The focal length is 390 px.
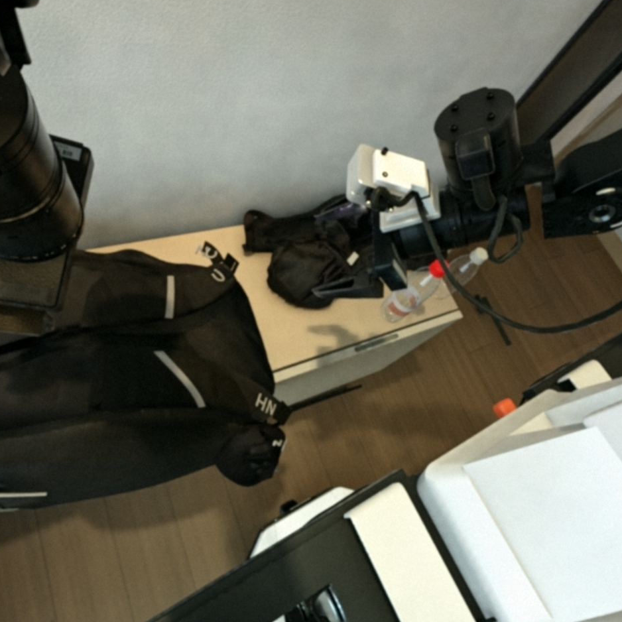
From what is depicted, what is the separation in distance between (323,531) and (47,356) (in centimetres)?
35.0

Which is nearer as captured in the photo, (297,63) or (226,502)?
(297,63)

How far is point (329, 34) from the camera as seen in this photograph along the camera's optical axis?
564 mm

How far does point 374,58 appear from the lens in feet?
2.072

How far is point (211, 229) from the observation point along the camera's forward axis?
34.55 inches

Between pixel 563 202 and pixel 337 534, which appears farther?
pixel 337 534

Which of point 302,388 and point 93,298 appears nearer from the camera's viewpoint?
point 93,298

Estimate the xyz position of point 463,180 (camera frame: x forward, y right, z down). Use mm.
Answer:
(312, 121, -103)

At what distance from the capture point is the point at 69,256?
24.8cm

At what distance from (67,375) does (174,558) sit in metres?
0.959

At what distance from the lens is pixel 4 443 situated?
42.6 centimetres

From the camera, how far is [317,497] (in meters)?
1.094

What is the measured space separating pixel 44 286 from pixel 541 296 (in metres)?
2.261

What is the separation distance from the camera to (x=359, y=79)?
657 mm

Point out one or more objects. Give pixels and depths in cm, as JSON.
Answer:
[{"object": "clear plastic bottle", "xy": [398, 308], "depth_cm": 84.2}]

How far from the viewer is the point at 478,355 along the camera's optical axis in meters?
1.759

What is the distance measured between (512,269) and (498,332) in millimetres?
420

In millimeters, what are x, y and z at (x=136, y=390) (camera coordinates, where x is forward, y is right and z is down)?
(459, -200, 93)
